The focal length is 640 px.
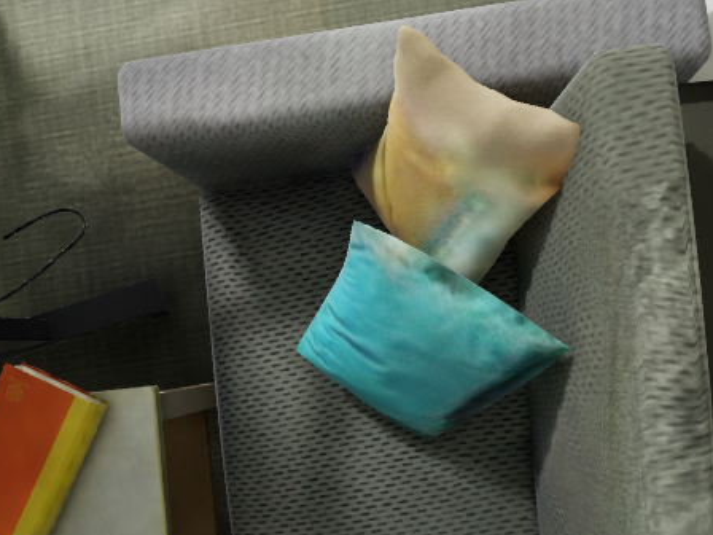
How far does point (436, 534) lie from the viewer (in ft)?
3.187

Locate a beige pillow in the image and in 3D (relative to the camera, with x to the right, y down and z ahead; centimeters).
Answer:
[433,156], at (9.8, -13.8, 80.3)

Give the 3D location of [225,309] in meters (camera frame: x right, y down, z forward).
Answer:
(-0.212, 0.070, 1.060)

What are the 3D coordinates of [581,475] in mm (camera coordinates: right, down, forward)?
(274, 253, 742)

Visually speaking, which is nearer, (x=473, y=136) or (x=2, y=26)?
(x=473, y=136)

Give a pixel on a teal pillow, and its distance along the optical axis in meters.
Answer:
[460,338], 0.768 meters

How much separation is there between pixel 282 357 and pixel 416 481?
0.287 meters

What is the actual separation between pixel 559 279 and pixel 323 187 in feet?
1.446

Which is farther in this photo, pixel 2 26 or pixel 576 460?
pixel 2 26

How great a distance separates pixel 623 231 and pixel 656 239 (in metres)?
0.035

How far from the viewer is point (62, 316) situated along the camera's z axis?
58.37 inches

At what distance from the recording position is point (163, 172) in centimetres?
155.9

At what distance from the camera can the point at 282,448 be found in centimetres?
100.4

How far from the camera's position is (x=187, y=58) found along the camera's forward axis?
88.9cm

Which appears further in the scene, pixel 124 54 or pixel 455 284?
pixel 124 54

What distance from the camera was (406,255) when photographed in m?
0.743

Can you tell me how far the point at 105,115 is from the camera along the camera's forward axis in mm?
1598

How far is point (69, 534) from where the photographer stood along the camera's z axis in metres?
1.031

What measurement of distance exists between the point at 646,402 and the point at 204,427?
0.906 meters
